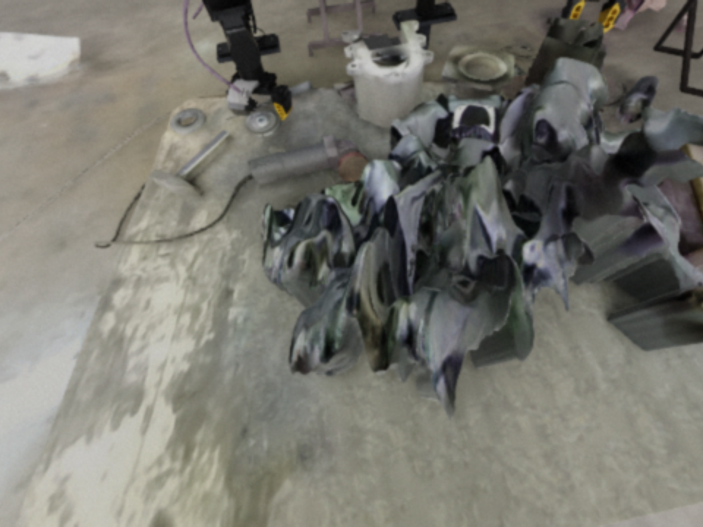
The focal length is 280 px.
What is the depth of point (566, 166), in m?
0.353
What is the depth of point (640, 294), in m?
0.517
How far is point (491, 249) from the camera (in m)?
0.335
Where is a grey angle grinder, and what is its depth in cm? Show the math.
Location: (306, 155)
Endpoints: (253, 177), (357, 144)
Apparent size = √((357 - 253)² + (177 - 144)²) = 109 px
True size ≈ 26.0 cm
Distance = focal length × true size / apparent size = 280 × 26.0 / 109 = 66.8 cm
